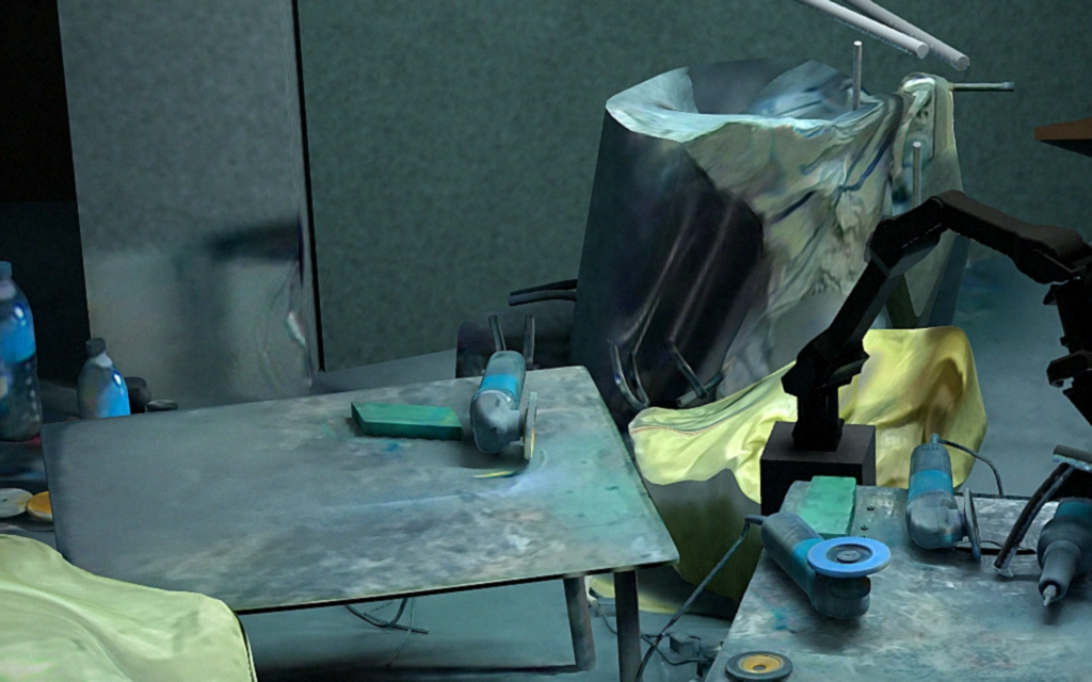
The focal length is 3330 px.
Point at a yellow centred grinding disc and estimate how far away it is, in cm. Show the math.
Pixel: (779, 669)
Opposite edges: (725, 666), (793, 666)
Size in the image = 793 - 725 = 68 px
Physical size ≈ 7.9 cm
Depth = focal length · physical size / size in the image = 3330 · 7.9 / 68 = 386.9 cm
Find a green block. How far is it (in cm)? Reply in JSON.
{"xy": [445, 429], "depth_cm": 445.1}
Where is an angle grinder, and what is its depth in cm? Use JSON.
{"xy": [925, 516], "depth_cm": 418.4}
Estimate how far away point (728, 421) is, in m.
4.918
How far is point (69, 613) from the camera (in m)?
3.853
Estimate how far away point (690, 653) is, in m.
4.768
